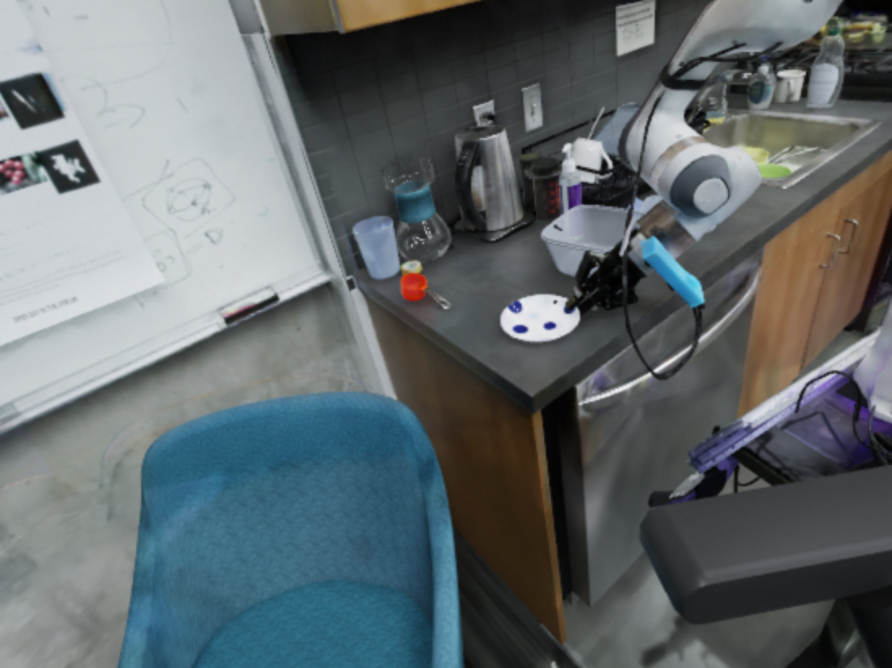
1. Depth to the polka dot plate at (517, 316), please. I need it in mm. Leave out the unit.
945
2. how long is the thing, the silver electric kettle at (494, 203)
I need it in mm. Leave out the unit.
241
3. Camera-to-glass coffee maker at (418, 216) range (mm)? Leave out the unit.
1142
4. Guess how far the silver electric kettle at (494, 203) is from the lens. I need it in mm. Leave out the unit.
1198
